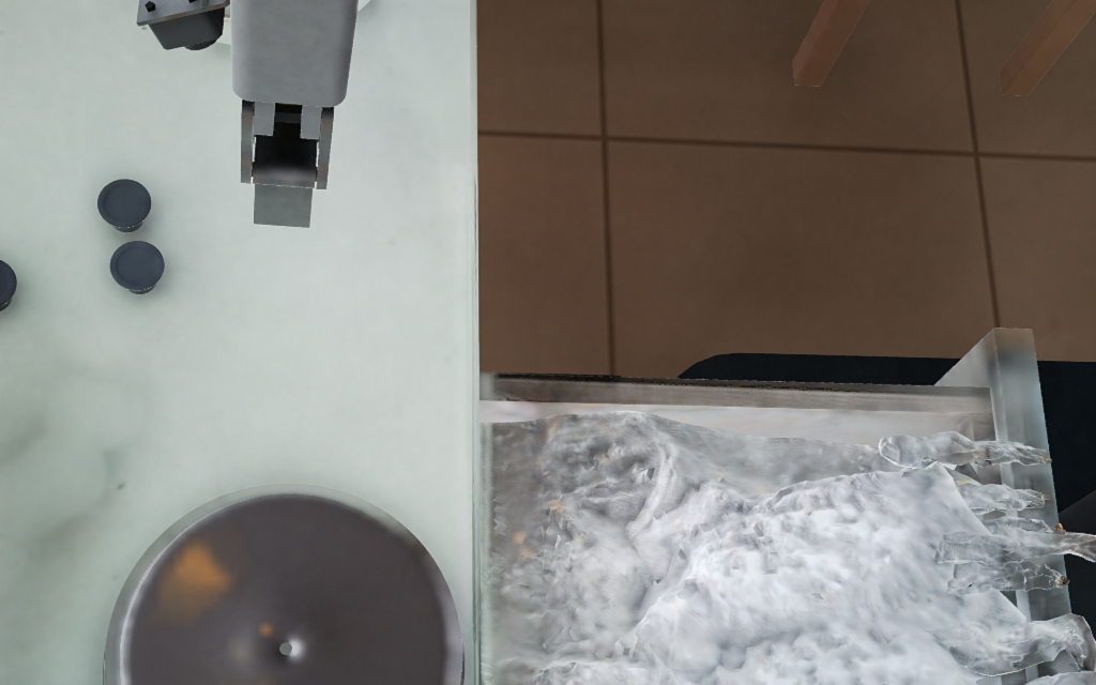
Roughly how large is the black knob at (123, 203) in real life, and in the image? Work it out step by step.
Physical size ≈ 2.5 cm
Edge pixels: (102, 189), (146, 218)
Apparent size = sqrt((146 - 102)^2 + (218 - 189)^2) = 53 px
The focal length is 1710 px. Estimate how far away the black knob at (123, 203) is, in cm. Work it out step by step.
Depth = focal length * physical size / apparent size = 1710 * 2.5 / 53 = 80.7 cm
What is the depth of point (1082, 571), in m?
1.025
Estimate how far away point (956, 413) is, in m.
0.915
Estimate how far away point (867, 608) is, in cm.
80.6
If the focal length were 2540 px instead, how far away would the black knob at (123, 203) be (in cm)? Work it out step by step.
Depth = focal length * physical size / apparent size = 2540 * 2.5 / 53 = 119.8 cm
